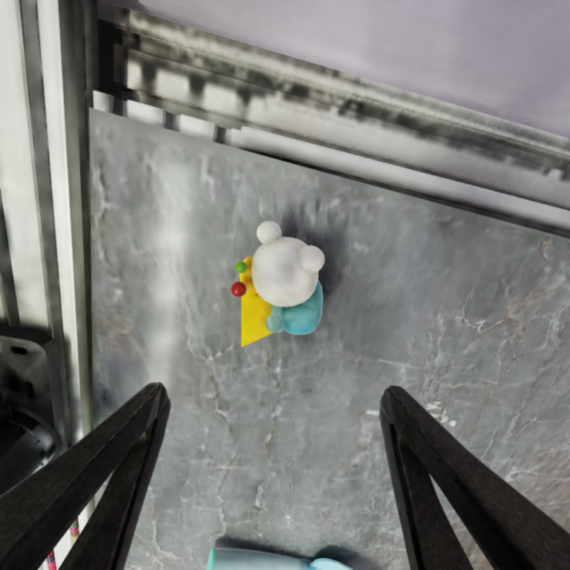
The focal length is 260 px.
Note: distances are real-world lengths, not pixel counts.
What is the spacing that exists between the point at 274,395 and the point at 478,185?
22.7cm

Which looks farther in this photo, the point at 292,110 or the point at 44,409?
the point at 44,409

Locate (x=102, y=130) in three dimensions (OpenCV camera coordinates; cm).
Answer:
(-10.1, -8.5, 14.3)

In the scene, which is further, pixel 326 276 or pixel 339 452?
pixel 339 452

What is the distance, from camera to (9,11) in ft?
0.41

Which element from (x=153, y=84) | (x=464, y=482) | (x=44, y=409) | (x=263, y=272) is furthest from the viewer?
(x=44, y=409)

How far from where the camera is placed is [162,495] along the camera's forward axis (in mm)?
257

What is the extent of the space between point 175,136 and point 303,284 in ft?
0.36

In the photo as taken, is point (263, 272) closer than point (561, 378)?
Yes

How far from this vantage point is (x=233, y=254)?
16.9 cm

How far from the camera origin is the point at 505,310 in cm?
18.4

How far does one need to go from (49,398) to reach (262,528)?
0.806 ft

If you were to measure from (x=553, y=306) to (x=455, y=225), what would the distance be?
100mm

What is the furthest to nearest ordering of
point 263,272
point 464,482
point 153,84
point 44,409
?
point 44,409 > point 153,84 > point 263,272 > point 464,482

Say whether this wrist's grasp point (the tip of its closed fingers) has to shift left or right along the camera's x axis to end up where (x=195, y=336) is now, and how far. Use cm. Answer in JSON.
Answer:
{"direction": "left", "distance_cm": 6.2}

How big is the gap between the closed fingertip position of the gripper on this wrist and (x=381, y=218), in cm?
12.3

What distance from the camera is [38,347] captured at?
178 mm

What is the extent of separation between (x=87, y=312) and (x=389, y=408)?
0.751ft

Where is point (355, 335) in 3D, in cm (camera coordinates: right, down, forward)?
(5.2, 3.7, 19.1)

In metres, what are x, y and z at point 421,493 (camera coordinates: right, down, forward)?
(0.042, 0.064, 0.080)

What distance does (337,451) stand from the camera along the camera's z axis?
0.23 metres

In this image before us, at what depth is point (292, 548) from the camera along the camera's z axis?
0.959 ft

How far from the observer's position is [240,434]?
227mm

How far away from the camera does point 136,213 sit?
0.16m

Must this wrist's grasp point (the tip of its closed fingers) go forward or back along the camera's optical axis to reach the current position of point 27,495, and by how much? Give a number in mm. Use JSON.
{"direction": "back", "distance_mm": 47}

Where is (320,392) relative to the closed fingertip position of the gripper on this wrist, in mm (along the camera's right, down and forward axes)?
(32, 43, 112)

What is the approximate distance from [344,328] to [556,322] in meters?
0.15
